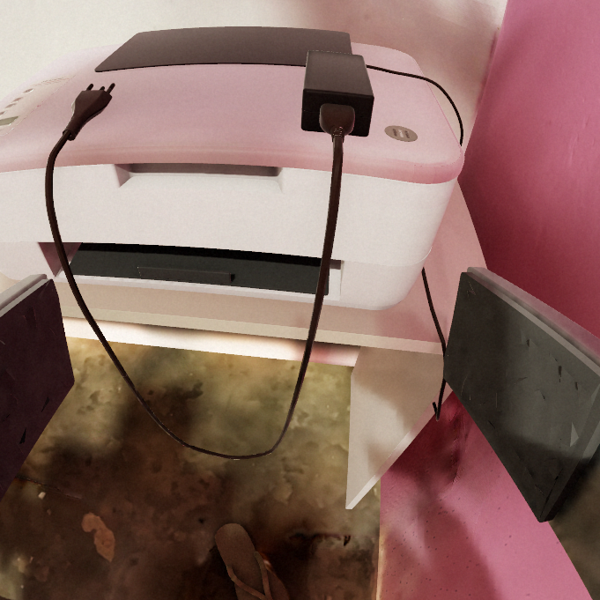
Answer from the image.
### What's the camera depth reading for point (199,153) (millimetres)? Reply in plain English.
Point (199,153) appears at a camera distance of 242mm.

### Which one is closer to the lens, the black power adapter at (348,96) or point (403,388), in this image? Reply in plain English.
In this photo, of the black power adapter at (348,96) and point (403,388), the one closer to the camera is the black power adapter at (348,96).

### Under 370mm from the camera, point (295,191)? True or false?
True

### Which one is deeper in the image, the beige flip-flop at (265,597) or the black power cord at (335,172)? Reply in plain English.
Ranking the black power cord at (335,172) and the beige flip-flop at (265,597) by depth, the farther comes out as the beige flip-flop.

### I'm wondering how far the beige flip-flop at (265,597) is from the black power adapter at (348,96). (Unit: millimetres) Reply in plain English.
A straight line from the black power adapter at (348,96) to the beige flip-flop at (265,597) would be 911mm long.

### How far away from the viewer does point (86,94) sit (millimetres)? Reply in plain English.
In this image, the depth of point (86,94) is roughly 261mm.

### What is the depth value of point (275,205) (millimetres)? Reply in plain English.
Point (275,205) lies at roughly 272mm from the camera.

